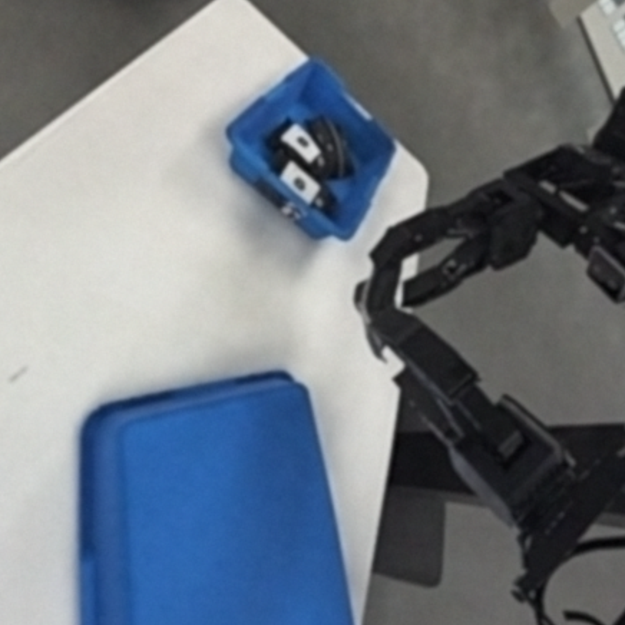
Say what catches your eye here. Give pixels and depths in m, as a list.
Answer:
- black packet (293, 138): 0.567 m
- blue bin (374, 146): 0.686 m

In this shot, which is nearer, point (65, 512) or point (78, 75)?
point (65, 512)

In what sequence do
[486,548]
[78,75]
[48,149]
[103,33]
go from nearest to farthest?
[48,149] < [78,75] < [103,33] < [486,548]

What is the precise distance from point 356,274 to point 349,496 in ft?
1.110

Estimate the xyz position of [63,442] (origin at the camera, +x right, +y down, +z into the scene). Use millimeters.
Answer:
(-226, 114, 361)

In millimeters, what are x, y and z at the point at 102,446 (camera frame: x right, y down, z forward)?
(-185, 115, 349)

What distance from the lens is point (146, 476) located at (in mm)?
318

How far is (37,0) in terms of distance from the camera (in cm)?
121.1

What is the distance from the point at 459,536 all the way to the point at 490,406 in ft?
5.788

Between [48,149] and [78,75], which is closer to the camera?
[48,149]

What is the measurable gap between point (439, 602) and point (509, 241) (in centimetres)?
167.1

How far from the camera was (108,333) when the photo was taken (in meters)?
0.399

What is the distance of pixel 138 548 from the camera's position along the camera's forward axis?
30.5 cm

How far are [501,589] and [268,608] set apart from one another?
1867 millimetres

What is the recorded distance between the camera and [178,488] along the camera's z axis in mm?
329

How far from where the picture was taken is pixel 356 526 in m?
0.501

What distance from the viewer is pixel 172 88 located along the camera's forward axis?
51.5 cm

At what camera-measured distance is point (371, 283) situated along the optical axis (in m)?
0.326
